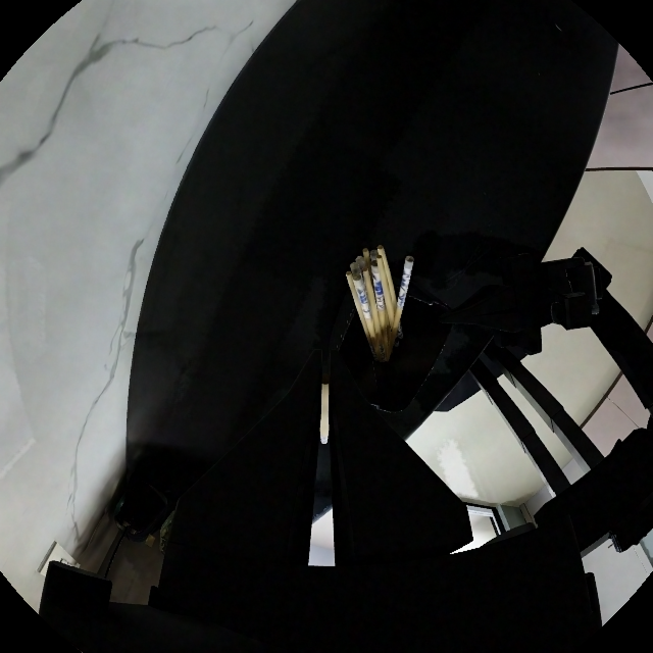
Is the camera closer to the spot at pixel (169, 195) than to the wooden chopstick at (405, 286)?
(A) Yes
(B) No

(B) No

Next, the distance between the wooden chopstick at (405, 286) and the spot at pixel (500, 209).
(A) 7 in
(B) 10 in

(B) 10 in

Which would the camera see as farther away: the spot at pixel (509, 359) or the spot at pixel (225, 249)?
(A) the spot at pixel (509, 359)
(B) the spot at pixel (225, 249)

(A) the spot at pixel (509, 359)

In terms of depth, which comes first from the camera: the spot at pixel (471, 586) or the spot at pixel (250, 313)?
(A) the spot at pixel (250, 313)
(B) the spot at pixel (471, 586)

(B) the spot at pixel (471, 586)

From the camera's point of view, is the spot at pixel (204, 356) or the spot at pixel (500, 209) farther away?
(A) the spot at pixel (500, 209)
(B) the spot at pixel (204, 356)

(B) the spot at pixel (204, 356)

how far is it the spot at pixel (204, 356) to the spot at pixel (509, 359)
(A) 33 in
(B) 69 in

(A) 33 in

